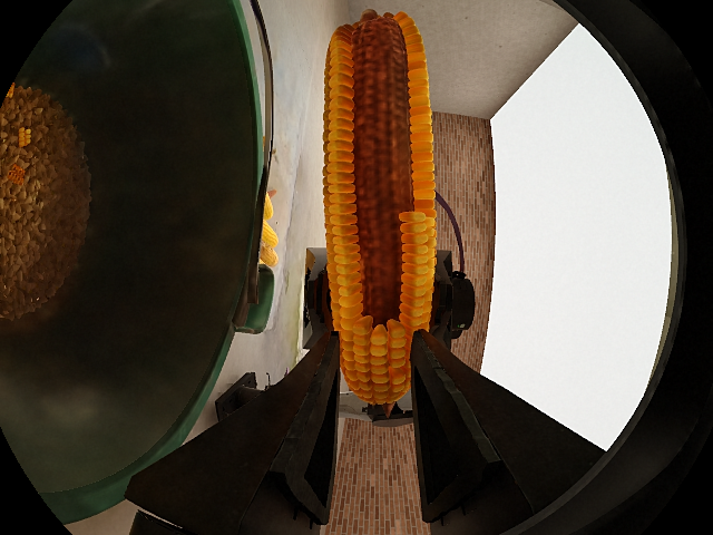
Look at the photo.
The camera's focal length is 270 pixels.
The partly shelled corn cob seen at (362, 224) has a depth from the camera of 4.0 inches.
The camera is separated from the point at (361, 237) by 4.1 inches.
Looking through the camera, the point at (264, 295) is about 8.6 inches away.
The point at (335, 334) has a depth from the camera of 3.7 inches.
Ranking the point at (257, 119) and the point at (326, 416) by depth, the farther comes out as the point at (257, 119).
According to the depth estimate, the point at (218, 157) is 8.2 inches from the camera.
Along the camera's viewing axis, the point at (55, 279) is 6.1 inches out.
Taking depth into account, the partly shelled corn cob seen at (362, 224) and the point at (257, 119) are 6.9 inches apart.
